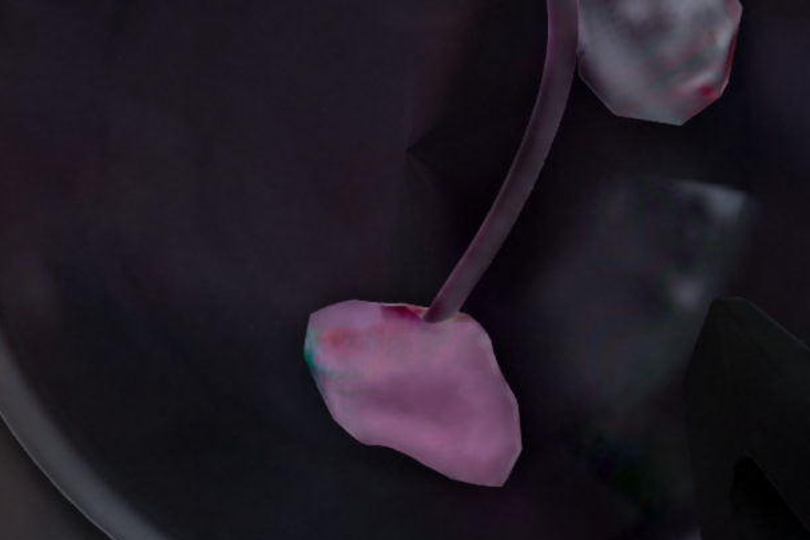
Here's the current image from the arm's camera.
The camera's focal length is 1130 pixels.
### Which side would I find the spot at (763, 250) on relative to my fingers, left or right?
That's right.

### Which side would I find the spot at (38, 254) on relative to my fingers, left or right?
That's left.

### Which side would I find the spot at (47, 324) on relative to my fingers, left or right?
That's left.

